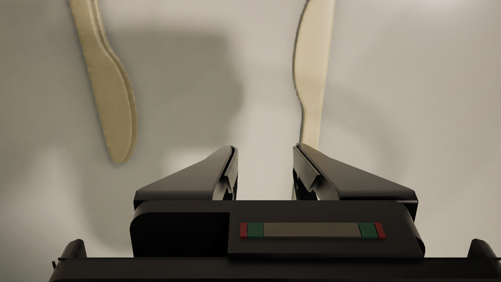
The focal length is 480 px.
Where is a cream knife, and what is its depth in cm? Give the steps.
Pixel: (310, 80)
Edges: (294, 71), (326, 75)
Apparent size = √((326 − 294)² + (75 − 71)²) = 32 px
True size ≈ 1.7 cm
Depth = focal length × true size / apparent size = 480 × 1.7 / 32 = 25.5 cm
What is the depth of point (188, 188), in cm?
12.7
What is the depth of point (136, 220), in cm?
11.9
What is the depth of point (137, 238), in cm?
12.1
